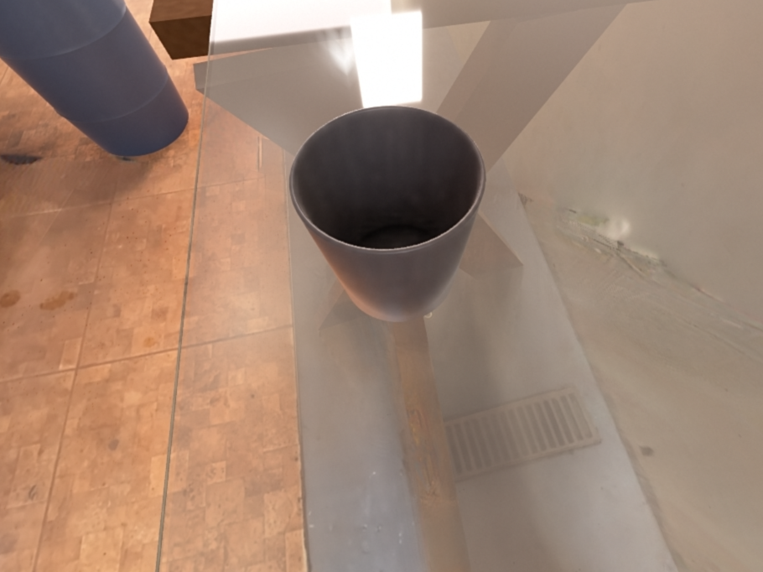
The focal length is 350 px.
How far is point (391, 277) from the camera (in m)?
0.153
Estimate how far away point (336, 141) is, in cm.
17.3
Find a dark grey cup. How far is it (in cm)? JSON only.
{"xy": [391, 172], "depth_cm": 20.3}
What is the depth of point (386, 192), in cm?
21.6
